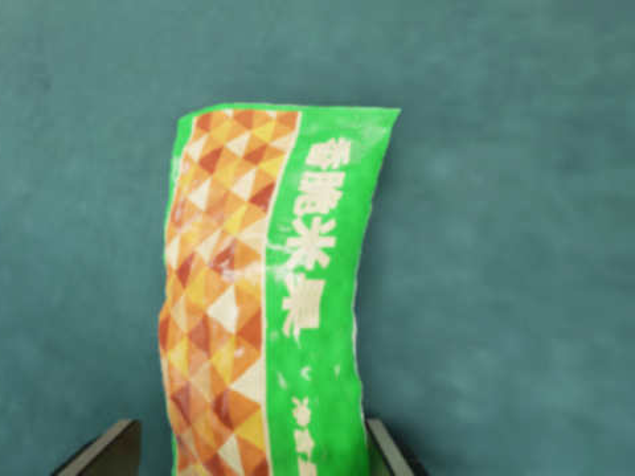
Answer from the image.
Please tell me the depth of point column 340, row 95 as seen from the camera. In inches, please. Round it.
approx. 6 inches

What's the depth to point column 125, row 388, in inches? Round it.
approx. 6 inches

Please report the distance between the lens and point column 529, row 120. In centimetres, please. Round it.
approx. 15 centimetres

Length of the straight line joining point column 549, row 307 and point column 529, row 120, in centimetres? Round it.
approx. 9 centimetres

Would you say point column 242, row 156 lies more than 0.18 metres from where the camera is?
no

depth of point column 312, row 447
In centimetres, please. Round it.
approx. 9 centimetres

